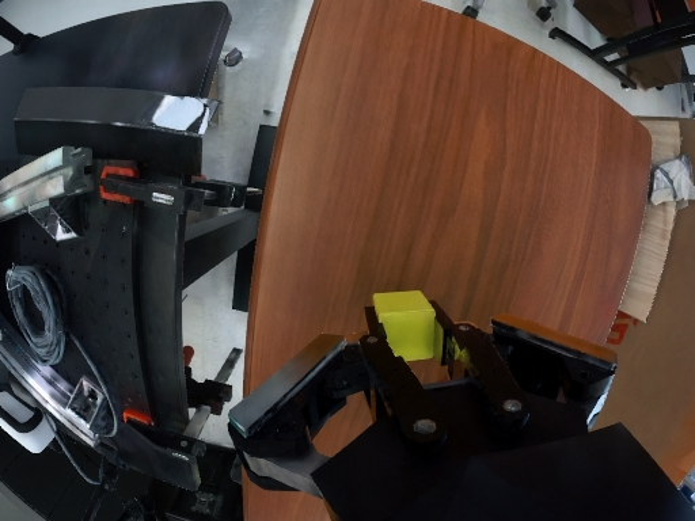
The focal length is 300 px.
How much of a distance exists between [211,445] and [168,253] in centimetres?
133.7

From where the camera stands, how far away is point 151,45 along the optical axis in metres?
0.181

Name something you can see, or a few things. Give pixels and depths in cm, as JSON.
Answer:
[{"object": "yellow block", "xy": [413, 307], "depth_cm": 14.7}, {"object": "dark grey angled sheet", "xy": [107, 114], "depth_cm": 18.1}, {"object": "coiled grey cable", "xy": [38, 289], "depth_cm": 18.2}, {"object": "crumpled tape", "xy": [671, 178], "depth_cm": 16.4}]

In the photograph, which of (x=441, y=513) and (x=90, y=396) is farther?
(x=90, y=396)

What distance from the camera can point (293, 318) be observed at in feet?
0.652

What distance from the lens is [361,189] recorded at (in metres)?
0.180

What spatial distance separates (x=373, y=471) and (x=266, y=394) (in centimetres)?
4.0

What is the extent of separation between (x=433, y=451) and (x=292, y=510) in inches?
12.77

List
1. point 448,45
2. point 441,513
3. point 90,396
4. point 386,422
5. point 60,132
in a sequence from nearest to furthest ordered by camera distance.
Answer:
point 441,513
point 386,422
point 448,45
point 60,132
point 90,396

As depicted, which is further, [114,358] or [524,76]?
[114,358]

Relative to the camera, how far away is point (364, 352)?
11.1 centimetres

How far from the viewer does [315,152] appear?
17.4 cm

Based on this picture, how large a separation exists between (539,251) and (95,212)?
1.237 feet

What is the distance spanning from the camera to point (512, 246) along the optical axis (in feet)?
0.634

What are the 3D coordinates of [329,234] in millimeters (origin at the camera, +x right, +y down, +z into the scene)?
(-11, -16, 186)

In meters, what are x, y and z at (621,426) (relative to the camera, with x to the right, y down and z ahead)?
(0.055, 0.034, 0.036)

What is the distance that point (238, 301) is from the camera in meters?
0.943

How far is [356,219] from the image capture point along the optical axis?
0.606 ft
